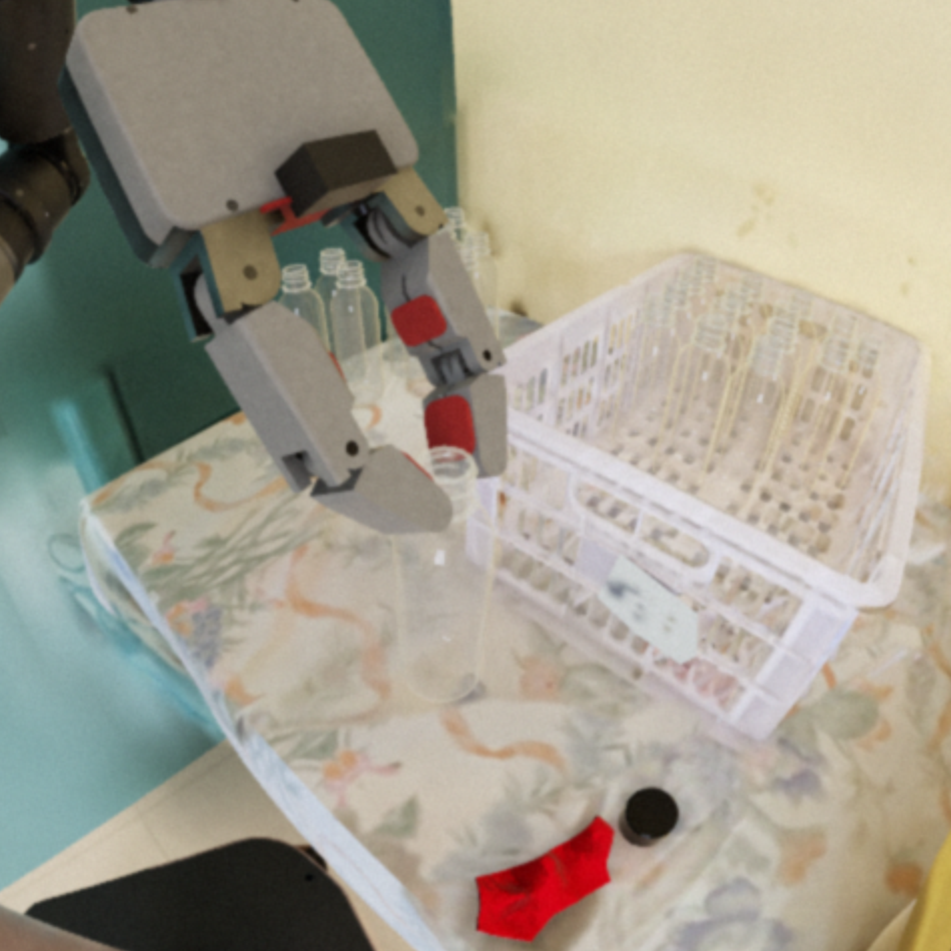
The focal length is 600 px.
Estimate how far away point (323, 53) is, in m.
0.234
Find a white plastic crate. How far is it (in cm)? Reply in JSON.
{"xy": [759, 689], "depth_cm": 32.8}
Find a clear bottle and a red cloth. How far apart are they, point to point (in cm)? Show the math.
Clear bottle: at (427, 601), depth ≈ 29.5 cm
Red cloth: at (549, 883), depth ≈ 27.8 cm
Difference across the image ≈ 18.0 cm
Depth difference = 29.5 - 27.8 = 1.7 cm
Distance = √(difference across the image² + depth difference²) = √(18.0² + 1.7²) = 18.1 cm
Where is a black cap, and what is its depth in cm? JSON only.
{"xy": [653, 803], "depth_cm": 31.4}
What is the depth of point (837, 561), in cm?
45.3
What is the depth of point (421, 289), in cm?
27.1
